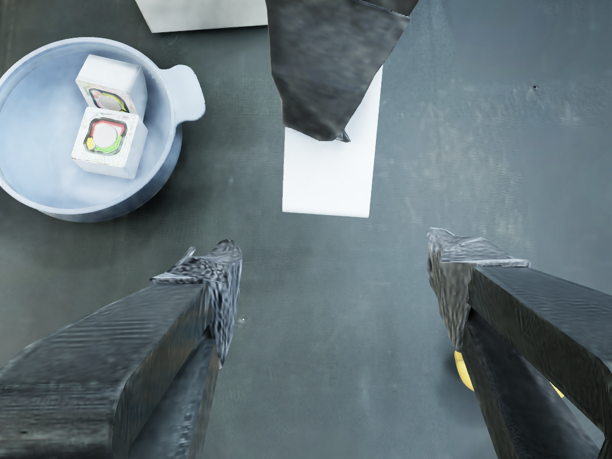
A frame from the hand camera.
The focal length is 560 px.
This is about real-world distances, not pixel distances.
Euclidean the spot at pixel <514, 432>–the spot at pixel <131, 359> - 7.1 cm
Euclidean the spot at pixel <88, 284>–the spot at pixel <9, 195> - 8.7 cm
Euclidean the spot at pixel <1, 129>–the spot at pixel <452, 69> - 31.4 cm
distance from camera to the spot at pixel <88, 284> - 36.9 cm
